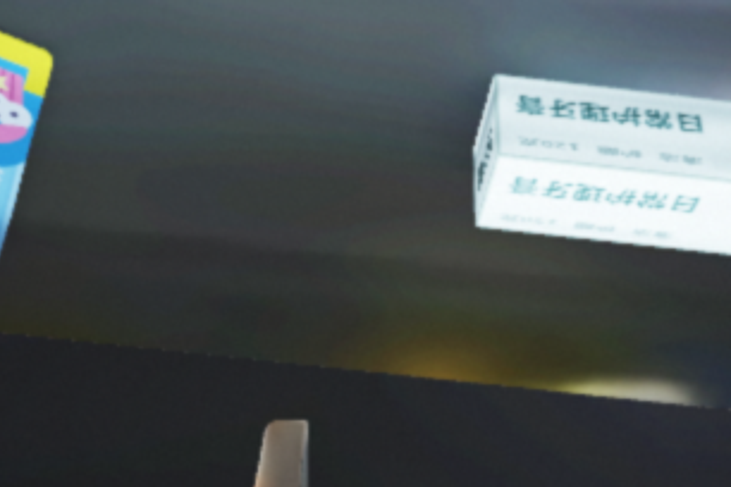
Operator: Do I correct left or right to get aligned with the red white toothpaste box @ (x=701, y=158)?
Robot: right
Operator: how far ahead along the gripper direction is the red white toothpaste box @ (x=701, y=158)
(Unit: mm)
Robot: 242 mm
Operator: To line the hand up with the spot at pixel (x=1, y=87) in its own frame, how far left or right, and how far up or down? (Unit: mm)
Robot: left by 180 mm, up by 33 mm
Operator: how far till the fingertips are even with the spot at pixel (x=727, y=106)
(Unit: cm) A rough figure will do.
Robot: 27 cm
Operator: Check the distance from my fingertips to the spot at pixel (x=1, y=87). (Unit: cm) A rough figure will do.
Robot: 34 cm
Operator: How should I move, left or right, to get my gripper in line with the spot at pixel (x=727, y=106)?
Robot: right
